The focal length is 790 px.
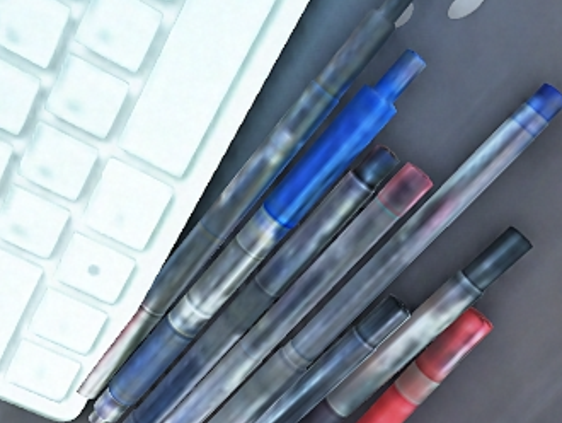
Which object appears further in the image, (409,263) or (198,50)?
(409,263)

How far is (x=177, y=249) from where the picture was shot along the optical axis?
0.715ft

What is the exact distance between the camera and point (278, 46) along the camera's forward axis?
196 millimetres

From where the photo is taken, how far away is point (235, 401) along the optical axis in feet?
0.762

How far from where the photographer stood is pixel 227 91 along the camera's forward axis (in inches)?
7.82

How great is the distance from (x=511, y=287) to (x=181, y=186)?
0.095 m

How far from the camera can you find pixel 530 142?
0.669ft

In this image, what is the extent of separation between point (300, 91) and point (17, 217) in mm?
81

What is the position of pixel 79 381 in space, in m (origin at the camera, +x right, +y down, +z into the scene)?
(-0.060, 0.050, 0.230)

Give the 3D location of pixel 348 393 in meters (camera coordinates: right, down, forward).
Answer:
(0.019, 0.052, 0.228)

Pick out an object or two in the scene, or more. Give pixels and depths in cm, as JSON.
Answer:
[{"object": "clear pen", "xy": [295, 367], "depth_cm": 22.5}, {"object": "blue click pen", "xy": [361, 128], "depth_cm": 20.1}, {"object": "capped pen", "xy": [397, 312], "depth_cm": 21.9}]

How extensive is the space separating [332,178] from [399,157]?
0.020 m

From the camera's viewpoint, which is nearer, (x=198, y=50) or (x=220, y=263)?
(x=198, y=50)

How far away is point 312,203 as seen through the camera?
0.210 meters

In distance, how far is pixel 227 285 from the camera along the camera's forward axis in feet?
0.713

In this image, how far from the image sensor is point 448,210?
20.9 cm
